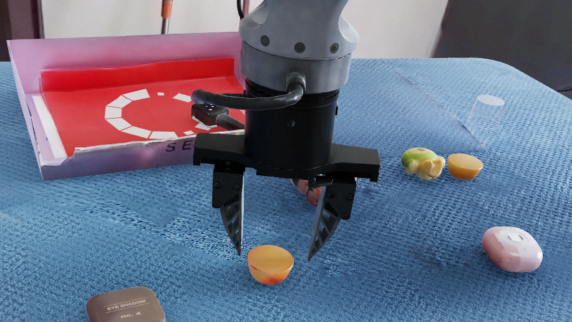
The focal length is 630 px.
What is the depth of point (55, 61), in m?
0.795
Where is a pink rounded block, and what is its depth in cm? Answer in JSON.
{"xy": [521, 246], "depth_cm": 57.9}
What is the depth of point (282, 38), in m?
0.396
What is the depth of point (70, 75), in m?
0.801
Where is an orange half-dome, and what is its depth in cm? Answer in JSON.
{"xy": [262, 264], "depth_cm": 52.9}
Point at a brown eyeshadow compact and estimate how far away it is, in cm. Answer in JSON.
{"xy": [138, 308], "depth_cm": 47.1}
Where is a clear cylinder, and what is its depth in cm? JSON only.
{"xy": [490, 105], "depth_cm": 83.8}
